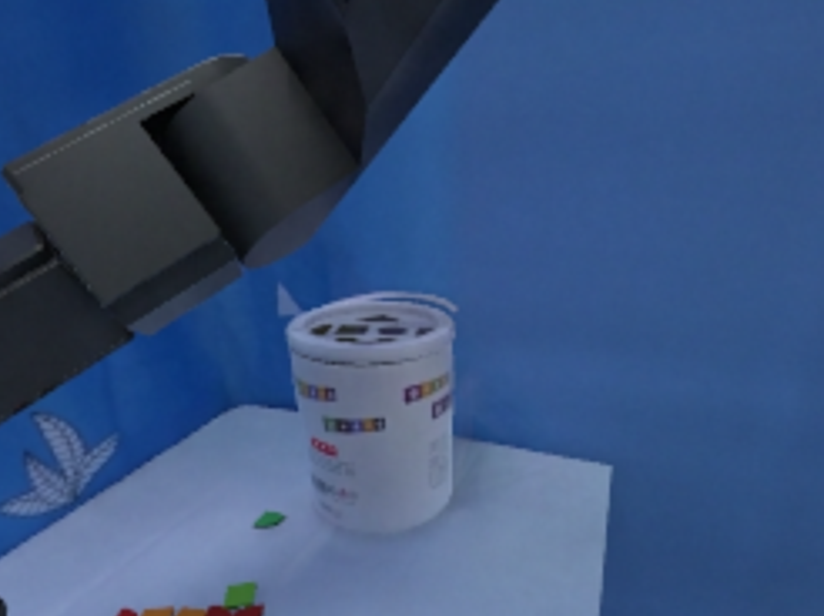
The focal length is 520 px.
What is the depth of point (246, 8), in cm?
63.1
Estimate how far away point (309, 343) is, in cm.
49.9
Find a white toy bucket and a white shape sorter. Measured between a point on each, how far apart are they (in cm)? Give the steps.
White toy bucket: pixel (406, 483), depth ≈ 54.4 cm
White shape sorter: pixel (306, 343), depth ≈ 50.1 cm
Difference across the image ≈ 17.5 cm
Depth difference = 54.4 − 50.1 = 4.3 cm
Total distance = √(difference across the image² + depth difference²) = √(17.5² + 4.3²) = 18.0 cm
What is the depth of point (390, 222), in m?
0.67
